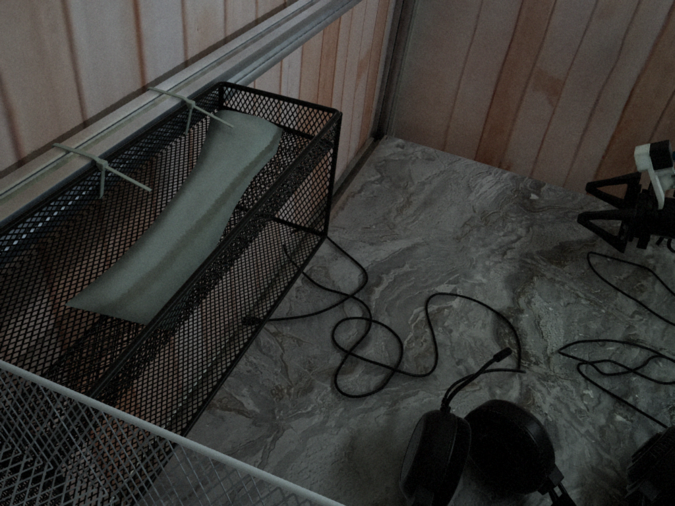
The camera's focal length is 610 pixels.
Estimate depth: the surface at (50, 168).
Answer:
Approximately 38.8 cm.
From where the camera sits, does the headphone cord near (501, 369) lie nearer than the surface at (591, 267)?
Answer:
Yes.
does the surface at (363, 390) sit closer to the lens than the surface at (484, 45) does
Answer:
Yes.
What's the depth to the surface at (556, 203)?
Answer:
Approximately 115.9 cm.
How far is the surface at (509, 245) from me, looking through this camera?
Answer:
Approximately 103.4 cm.
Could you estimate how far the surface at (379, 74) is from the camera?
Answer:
Approximately 121.3 cm.
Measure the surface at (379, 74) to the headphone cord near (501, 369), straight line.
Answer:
Approximately 70.8 cm.
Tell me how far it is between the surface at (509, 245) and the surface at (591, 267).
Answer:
Approximately 13.8 cm.
